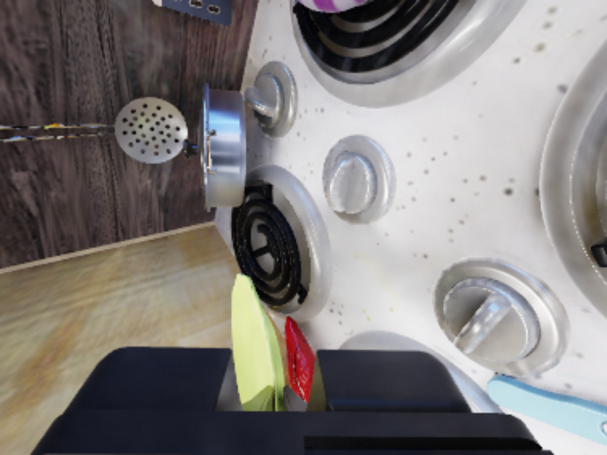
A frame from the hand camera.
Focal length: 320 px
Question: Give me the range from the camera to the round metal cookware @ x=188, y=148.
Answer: about 9.1 in

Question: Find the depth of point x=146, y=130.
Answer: about 9.0 in

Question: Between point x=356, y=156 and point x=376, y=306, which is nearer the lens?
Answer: point x=356, y=156

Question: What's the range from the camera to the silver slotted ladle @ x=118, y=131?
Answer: about 8.4 in

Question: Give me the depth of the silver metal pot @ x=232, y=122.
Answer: about 8.0 in

